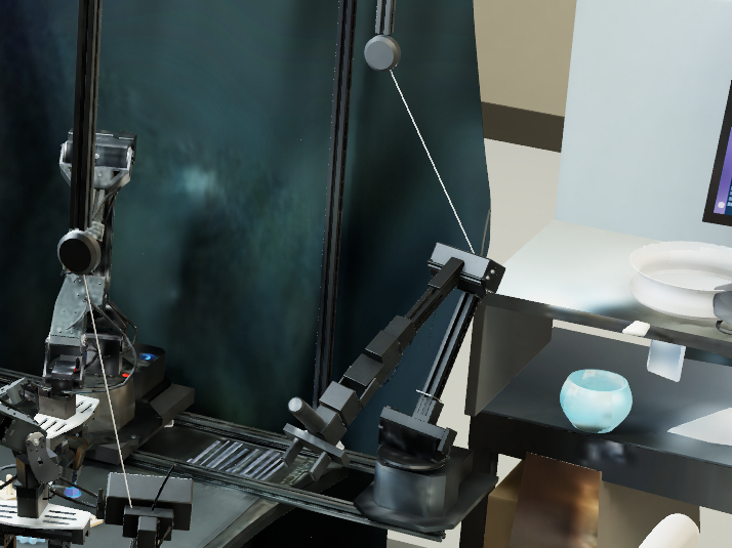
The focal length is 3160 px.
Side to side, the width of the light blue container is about 11 cm.
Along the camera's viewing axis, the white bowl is 488 cm out.
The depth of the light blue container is 483 cm.
